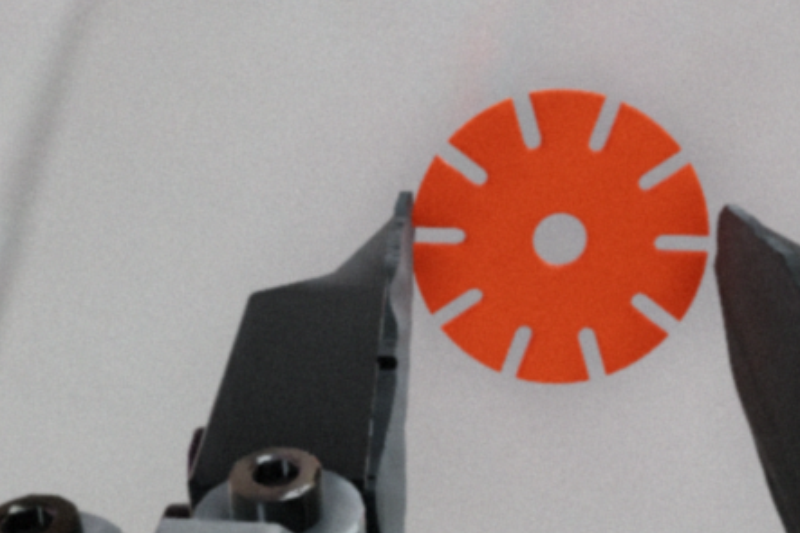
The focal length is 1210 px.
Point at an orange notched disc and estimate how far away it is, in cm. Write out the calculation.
Pixel: (502, 239)
Edges: (560, 88), (560, 383)
Apparent size = 383 - 88 = 295 px
True size ≈ 3.3 cm
Distance from the camera = focal length × true size / apparent size = 1210 × 3.3 / 295 = 13.5 cm
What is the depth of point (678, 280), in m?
0.135
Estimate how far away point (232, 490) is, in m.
0.068
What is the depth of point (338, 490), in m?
0.072
